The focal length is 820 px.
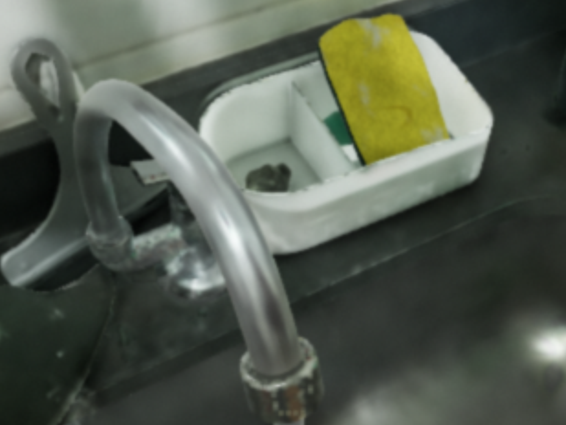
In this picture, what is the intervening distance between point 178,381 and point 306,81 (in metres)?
0.220

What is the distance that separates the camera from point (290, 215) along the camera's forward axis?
49.7 cm

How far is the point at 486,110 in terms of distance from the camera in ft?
1.787

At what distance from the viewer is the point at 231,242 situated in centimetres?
23.5

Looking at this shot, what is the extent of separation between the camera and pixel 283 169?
0.542 metres

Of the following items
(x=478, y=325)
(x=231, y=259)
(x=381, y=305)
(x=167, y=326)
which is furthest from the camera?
(x=478, y=325)

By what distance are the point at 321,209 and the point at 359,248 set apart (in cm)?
4.4

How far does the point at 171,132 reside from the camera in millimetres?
257

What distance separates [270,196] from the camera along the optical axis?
1.586 ft

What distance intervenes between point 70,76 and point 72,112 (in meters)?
0.023

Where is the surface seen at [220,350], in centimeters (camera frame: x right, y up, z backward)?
(-3.8, -8.3, -49.8)

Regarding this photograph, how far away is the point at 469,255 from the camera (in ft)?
1.896

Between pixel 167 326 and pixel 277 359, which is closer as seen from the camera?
pixel 277 359

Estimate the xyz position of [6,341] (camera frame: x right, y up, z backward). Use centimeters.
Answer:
(-15.8, -7.3, -47.0)

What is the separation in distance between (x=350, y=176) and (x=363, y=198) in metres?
0.026

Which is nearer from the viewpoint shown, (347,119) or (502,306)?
(347,119)

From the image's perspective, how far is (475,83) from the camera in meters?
0.647

